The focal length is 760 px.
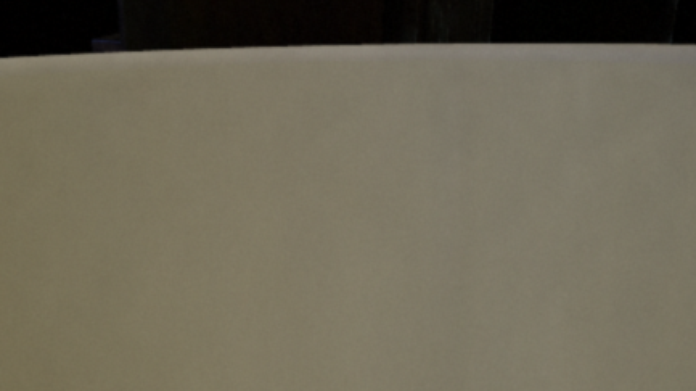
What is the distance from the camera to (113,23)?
0.46 m

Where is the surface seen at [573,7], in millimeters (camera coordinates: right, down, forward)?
(122, -102, 417)

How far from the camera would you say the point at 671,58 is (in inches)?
2.79

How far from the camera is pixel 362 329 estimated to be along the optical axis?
89 millimetres

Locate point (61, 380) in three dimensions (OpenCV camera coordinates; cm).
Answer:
(-2.9, 1.9, 7.7)

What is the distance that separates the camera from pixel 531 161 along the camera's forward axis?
0.265 ft

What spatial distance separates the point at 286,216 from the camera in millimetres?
87

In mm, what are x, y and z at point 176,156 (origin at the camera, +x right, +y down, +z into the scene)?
(-19, -4, 83)

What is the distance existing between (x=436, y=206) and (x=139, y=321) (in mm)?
35

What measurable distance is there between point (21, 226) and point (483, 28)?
252 millimetres

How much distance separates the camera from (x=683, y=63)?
2.75 inches

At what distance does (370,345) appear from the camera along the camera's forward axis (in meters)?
0.09

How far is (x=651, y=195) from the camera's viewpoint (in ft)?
0.24

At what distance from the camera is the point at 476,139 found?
0.08 metres

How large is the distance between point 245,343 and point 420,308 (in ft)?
0.07
